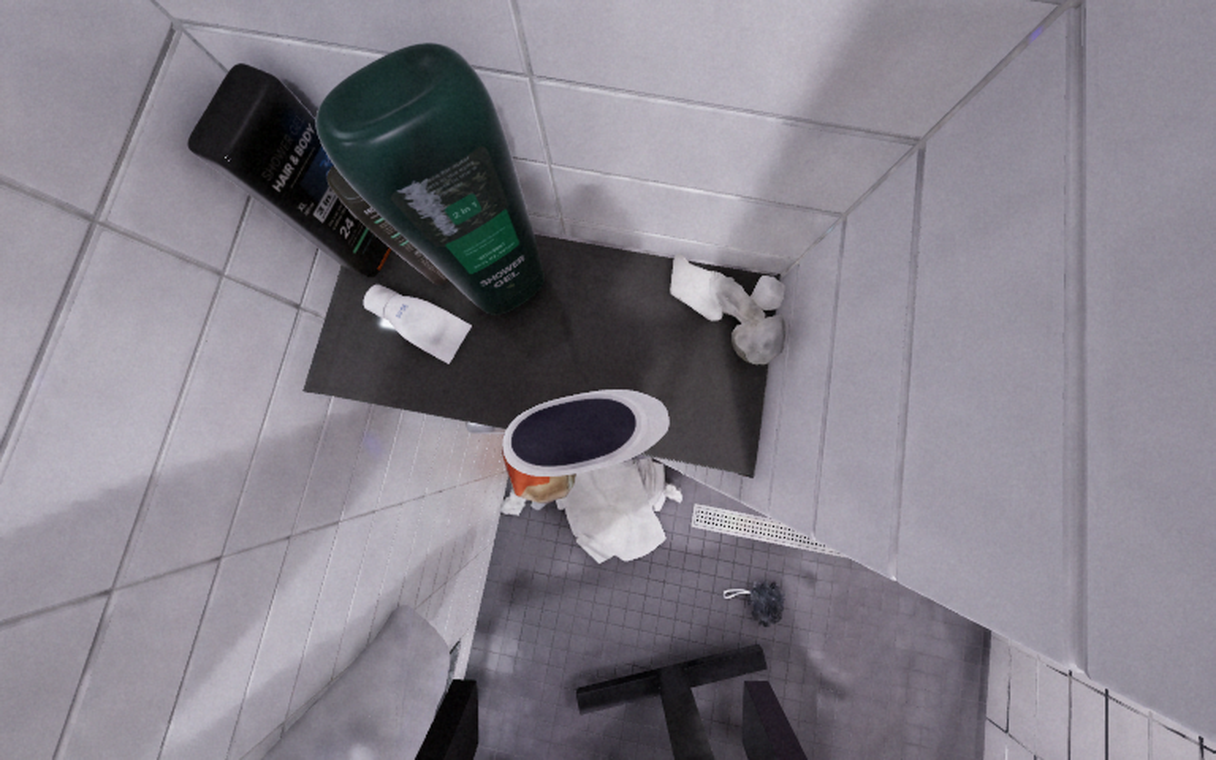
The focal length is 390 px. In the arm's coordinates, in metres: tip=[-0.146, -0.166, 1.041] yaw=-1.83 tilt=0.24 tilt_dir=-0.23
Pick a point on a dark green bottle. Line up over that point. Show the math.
Dark green bottle: at (415, 159)
Going straight down, the gripper lands at: (610, 464)
Gap right in the image ≈ -0.093 m
Gap up in the image ≈ 0.210 m
Image right, in the arm's axes = (cos(yaw), sin(yaw)) = (cos(-1.83), sin(-1.83)) = (-0.256, -0.967)
Image up, in the arm's axes = (-sin(yaw), cos(yaw)) = (0.967, -0.256)
Move = gap right · image right + gap up · image up = -0.093 · (-0.256, -0.967) + 0.210 · (0.967, -0.256) = (0.227, 0.036) m
Goal = tip + move = (-0.146, -0.166) + (0.227, 0.036) = (0.081, -0.130) m
Distance to move = √(0.227² + 0.036²) = 0.230 m
Lined up before the move (within 0.02 m)? 0.230 ≥ 0.02, so no
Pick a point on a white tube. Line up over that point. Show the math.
White tube: at (436, 338)
Going straight down, the gripper lands at: (610, 464)
Gap right in the image ≈ -0.171 m
Gap up in the image ≈ 0.176 m
Image right, in the arm's axes = (cos(yaw), sin(yaw)) = (cos(-1.83), sin(-1.83)) = (-0.256, -0.967)
Image up, in the arm's axes = (-sin(yaw), cos(yaw)) = (0.967, -0.256)
Move = gap right · image right + gap up · image up = -0.171 · (-0.256, -0.967) + 0.176 · (0.967, -0.256) = (0.214, 0.120) m
Goal = tip + move = (-0.146, -0.166) + (0.214, 0.120) = (0.068, -0.046) m
Distance to move = √(0.214² + 0.120²) = 0.245 m
Lined up before the move (within 0.02 m)? 0.245 ≥ 0.02, so no
